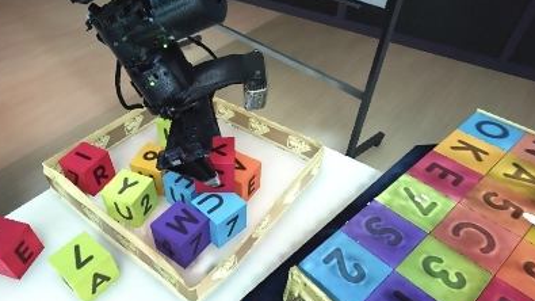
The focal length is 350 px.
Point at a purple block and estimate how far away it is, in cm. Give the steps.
Pixel: (179, 244)
Opposite edges: (162, 212), (201, 252)
Apparent size = √((201 − 162)² + (252 − 212)²) = 56 px
Actual size ≈ 6.9 cm
Distance = focal length × actual size / apparent size = 350 × 6.9 / 56 = 43.1 cm
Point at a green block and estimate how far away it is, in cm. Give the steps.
Pixel: (91, 259)
Opposite edges: (66, 244), (105, 289)
Apparent size = √((105 − 66)² + (289 − 244)²) = 60 px
Actual size ≈ 6.8 cm
Distance = focal length × actual size / apparent size = 350 × 6.8 / 60 = 39.7 cm
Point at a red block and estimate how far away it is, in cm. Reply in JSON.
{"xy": [15, 250], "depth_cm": 41.3}
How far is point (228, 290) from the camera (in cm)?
41.0
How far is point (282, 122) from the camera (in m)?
1.862
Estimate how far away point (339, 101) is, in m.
1.980
